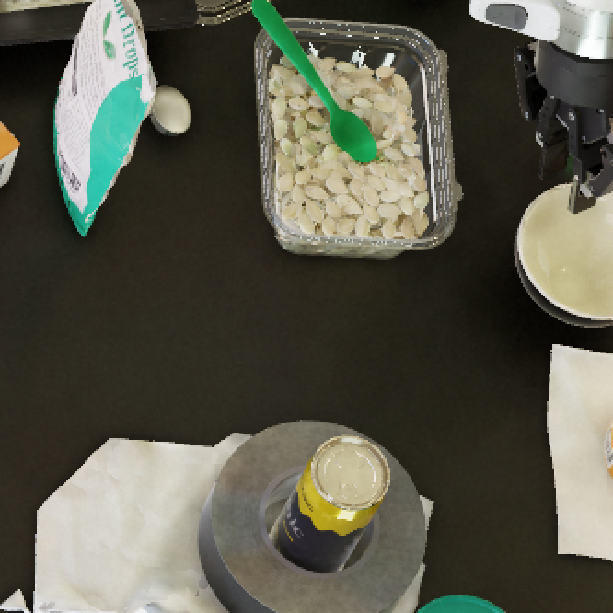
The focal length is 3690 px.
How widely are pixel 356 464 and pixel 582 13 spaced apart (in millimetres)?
349

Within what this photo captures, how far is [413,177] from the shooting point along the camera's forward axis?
8.969ft

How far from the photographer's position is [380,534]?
102.23 inches

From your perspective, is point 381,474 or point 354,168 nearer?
point 381,474

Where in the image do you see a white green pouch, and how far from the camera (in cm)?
[113,72], 259.6 cm

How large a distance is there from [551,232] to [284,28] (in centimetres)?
25.2

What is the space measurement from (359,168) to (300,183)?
49mm

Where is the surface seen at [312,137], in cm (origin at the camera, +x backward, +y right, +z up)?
(-274.8, 0.4, 12.6)

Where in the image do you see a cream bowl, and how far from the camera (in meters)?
(577, 253), 2.777 meters

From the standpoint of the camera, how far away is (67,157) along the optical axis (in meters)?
2.679

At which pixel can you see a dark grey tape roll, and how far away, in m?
[350, 597], 2.570 m

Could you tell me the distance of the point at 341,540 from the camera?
2536 mm

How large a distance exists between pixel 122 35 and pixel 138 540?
35.5 centimetres

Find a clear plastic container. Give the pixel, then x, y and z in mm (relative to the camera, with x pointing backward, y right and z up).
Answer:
[420, 74], at (-2779, 86, 175)

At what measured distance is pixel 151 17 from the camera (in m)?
2.753

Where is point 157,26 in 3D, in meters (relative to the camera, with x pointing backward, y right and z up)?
(-2.750, -0.111, 0.208)

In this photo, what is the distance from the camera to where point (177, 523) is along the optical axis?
103.07 inches

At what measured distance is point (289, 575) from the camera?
101.05 inches

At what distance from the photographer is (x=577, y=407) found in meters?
2.725
